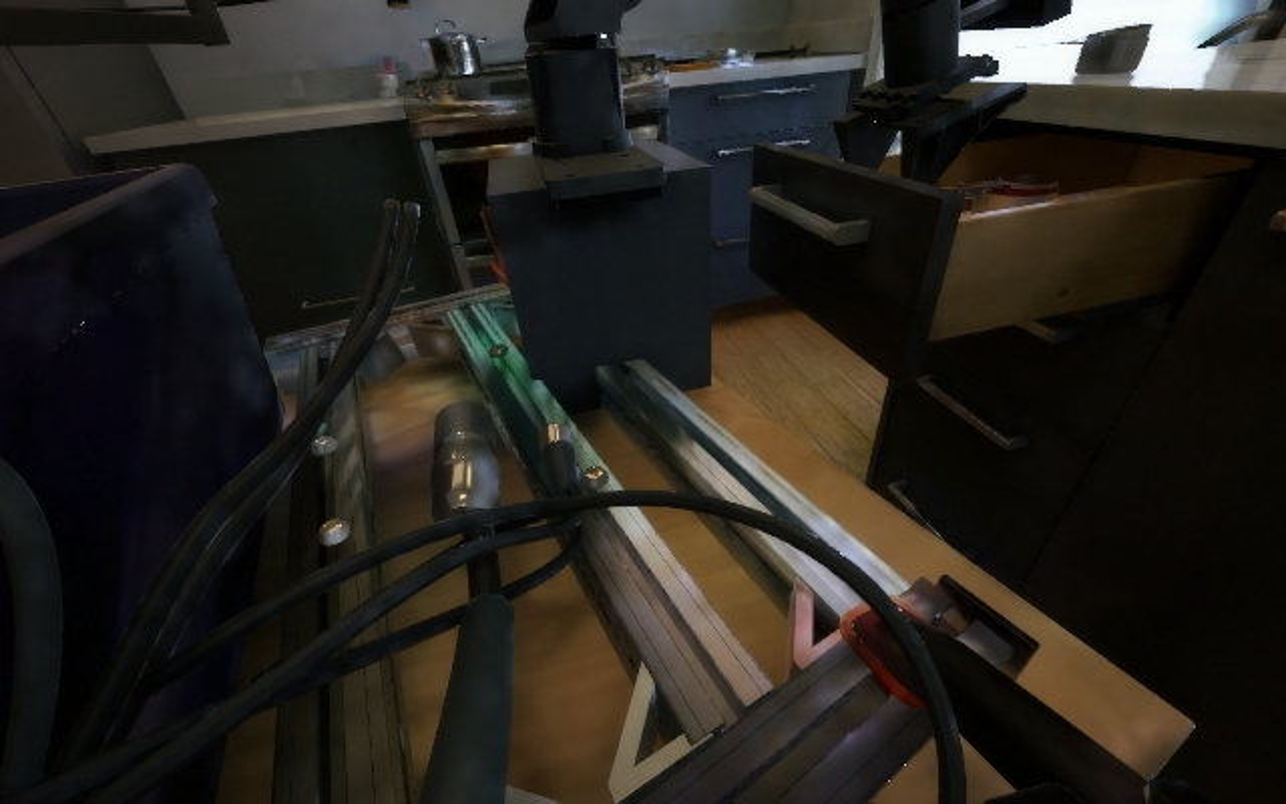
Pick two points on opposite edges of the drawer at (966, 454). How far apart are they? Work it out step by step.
Physical size ~ 30.8 cm
Edges: (892, 406), (1062, 516)
Size in the image = sqrt((1062 - 892)**2 + (516 - 406)**2) = 202 px
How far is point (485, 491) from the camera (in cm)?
20.6
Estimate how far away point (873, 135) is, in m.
0.504
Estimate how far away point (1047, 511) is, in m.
0.642
